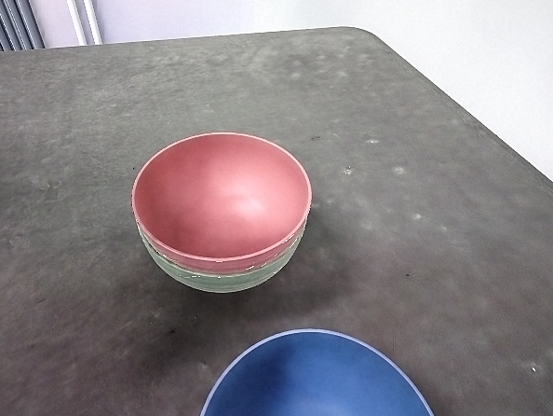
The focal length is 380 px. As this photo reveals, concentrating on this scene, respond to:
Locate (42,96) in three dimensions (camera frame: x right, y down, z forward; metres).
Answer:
(-0.332, -0.158, 0.529)

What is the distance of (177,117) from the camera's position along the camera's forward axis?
1.724 feet

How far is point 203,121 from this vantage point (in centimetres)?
52.6

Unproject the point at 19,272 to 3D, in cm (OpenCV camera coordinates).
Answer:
(-23.8, 6.0, 34.5)

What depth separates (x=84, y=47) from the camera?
63.3 cm

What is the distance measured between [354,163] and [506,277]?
0.707 ft

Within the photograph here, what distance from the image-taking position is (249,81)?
0.609 m

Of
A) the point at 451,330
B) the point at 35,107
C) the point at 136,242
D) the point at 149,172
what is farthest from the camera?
the point at 35,107

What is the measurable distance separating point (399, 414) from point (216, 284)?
0.513 ft

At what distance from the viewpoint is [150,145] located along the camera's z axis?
1.577ft

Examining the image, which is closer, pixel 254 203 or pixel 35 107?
pixel 254 203

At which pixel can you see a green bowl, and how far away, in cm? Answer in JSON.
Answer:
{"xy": [170, 268], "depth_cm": 28.6}

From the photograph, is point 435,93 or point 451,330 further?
point 435,93

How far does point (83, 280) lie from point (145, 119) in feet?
0.831

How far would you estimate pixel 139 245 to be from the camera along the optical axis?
377mm

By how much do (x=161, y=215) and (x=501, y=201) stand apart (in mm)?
408

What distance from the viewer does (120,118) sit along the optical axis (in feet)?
1.680

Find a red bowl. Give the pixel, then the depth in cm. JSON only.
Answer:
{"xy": [250, 193], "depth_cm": 38.3}

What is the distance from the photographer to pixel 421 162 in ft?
1.675
